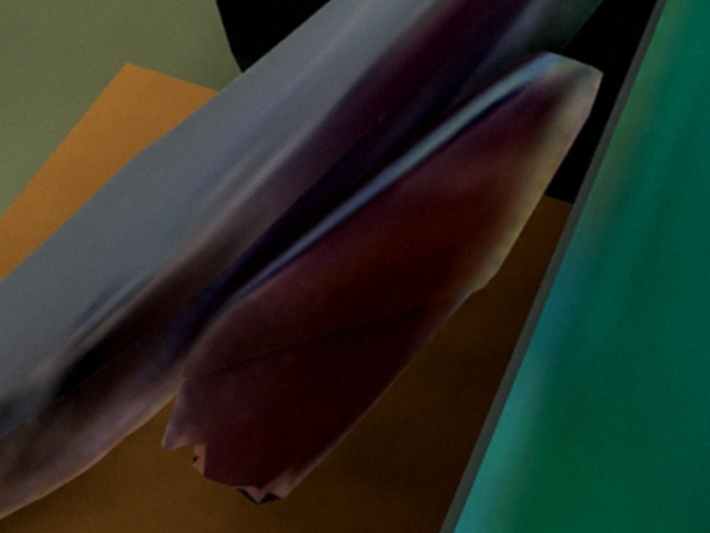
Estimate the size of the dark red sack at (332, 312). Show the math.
True size ~ 18.2 cm
Endpoints: (193, 463), (568, 58)
Size in pixels = sqrt((568 - 193)**2 + (463 - 58)**2) = 552 px
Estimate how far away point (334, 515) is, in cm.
34.3
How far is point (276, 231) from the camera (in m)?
0.229
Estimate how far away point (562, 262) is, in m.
0.123
